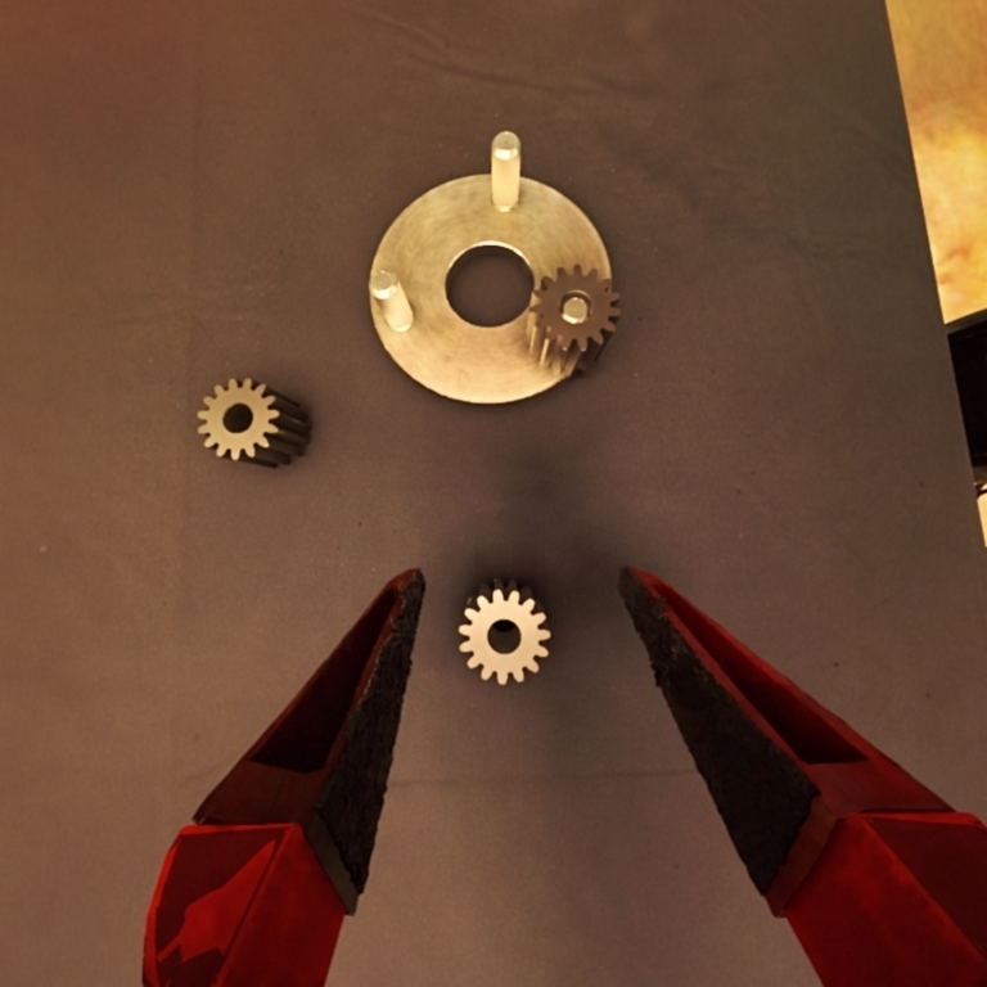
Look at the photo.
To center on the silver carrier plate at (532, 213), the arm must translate right.
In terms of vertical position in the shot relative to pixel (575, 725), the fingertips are further up.
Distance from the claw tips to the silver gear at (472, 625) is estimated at 5.1 cm.
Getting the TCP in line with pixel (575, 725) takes 3.3 cm to the right and 10.5 cm down.
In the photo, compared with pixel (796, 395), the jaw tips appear lower.
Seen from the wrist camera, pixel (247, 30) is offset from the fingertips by 17.4 cm to the left.
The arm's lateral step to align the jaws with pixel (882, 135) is 22.1 cm to the right.
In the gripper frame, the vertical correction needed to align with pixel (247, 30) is 28.0 cm up.
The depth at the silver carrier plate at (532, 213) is 16.8 cm.
